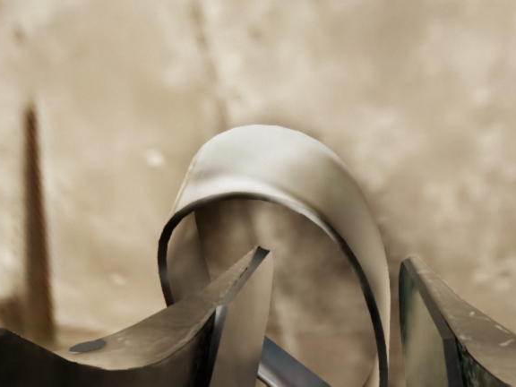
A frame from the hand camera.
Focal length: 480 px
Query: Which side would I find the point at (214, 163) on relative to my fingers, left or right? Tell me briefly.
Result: From what I can see, left.
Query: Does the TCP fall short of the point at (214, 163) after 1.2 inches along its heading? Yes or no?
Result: no
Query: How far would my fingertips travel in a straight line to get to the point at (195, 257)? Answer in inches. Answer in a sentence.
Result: It's 2.0 inches.
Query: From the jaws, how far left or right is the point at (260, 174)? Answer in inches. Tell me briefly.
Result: For the point at (260, 174): 0.8 inches left.
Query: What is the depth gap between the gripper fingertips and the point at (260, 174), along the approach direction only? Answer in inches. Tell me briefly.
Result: Roughly 0.2 inches ahead of the tips.
